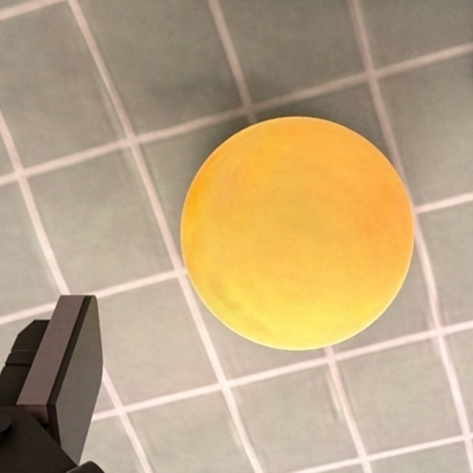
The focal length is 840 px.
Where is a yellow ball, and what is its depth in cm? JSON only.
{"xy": [272, 260], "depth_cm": 19.7}
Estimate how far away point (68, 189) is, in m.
0.259
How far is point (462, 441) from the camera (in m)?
0.301
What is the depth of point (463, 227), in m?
0.263
